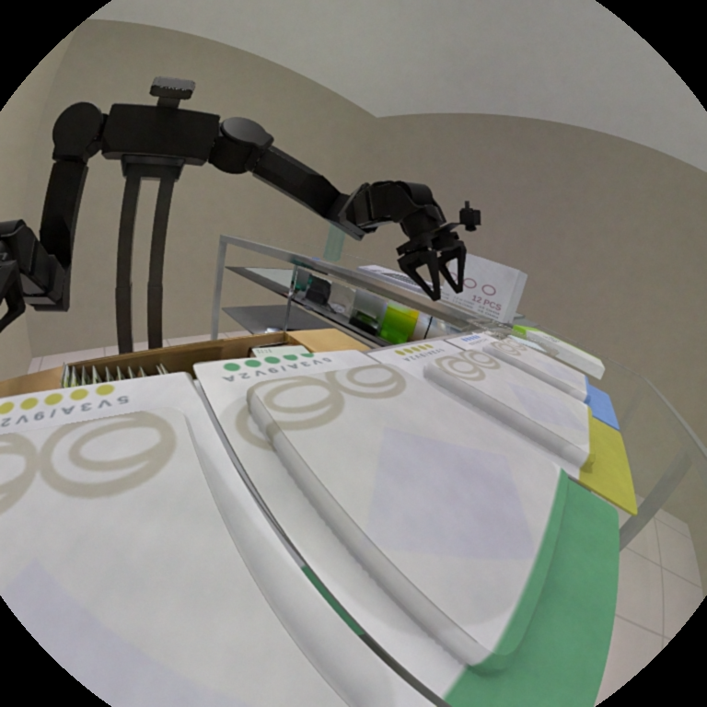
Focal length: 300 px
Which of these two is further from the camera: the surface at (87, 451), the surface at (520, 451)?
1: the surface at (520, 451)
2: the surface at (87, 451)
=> 1: the surface at (520, 451)
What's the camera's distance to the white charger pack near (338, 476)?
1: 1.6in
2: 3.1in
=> 2: 3.1in
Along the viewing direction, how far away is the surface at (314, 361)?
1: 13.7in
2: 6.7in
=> 2: 6.7in
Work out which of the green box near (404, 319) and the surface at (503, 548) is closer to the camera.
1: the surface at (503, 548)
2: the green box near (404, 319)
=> 1: the surface at (503, 548)
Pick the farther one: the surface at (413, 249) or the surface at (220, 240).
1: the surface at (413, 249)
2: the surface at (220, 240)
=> 2: the surface at (220, 240)
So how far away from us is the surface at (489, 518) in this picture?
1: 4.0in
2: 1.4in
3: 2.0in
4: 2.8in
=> 4: 2.8in
